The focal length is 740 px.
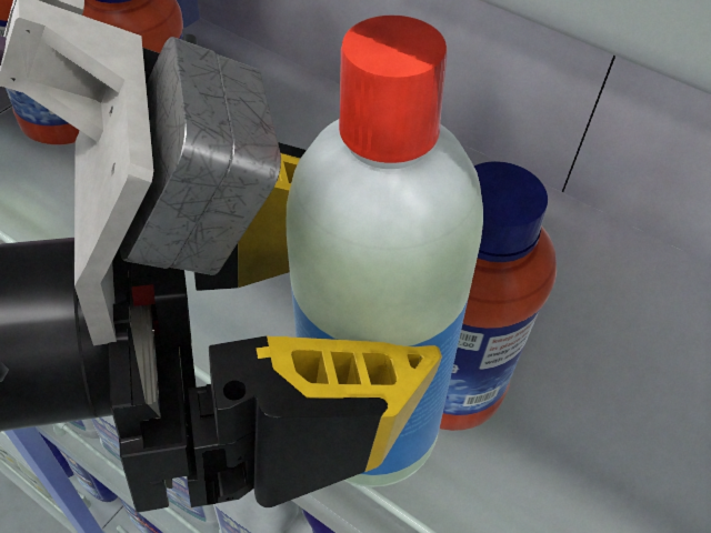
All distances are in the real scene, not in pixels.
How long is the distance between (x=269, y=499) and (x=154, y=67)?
13.1 cm

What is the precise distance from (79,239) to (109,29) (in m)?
0.051

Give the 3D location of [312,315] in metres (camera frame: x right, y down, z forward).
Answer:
(-0.013, 0.015, 0.229)

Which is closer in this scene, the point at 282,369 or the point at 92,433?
the point at 282,369

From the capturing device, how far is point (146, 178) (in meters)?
0.153

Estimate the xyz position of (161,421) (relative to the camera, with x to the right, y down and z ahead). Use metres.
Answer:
(-0.055, 0.044, 0.208)

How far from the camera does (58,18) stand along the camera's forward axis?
0.170 meters

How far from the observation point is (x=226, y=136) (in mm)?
156

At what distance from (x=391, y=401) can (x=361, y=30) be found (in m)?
0.101

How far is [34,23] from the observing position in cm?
16.5

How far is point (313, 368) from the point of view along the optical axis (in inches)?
8.48

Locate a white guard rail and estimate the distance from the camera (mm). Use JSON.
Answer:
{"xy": [371, 494], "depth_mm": 378}

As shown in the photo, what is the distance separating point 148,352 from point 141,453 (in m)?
0.027

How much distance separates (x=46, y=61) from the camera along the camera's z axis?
6.79 inches

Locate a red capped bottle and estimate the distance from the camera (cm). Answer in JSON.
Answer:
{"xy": [397, 183], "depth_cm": 19.2}

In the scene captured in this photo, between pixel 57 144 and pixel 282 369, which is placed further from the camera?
pixel 57 144

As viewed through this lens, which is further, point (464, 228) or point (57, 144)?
point (57, 144)

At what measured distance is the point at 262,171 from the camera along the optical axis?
0.526ft

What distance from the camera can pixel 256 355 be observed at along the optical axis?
0.199 metres
